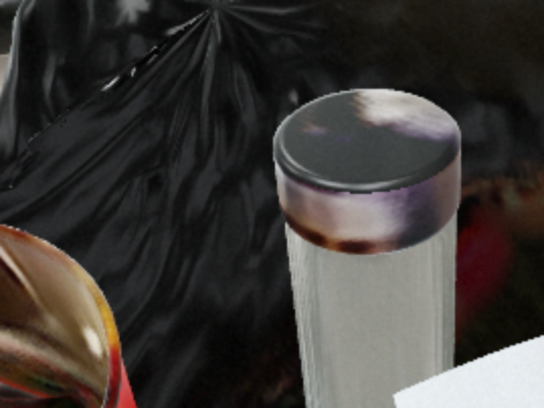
Comparing the cylindrical container @ column 389, row 318 and the spot at column 172, row 23, the more distant object is the spot at column 172, row 23.
The Euclidean distance from the cylindrical container @ column 389, row 318 to the spot at column 314, row 29 measures 0.224 m.
The spot at column 59, row 316 sits 0.297 m from the camera.
In camera coordinates, the spot at column 387, row 221 has a depth of 0.292 m.
Of the spot at column 449, row 374 and the spot at column 63, row 209, the one with the larger depth is the spot at column 63, row 209.
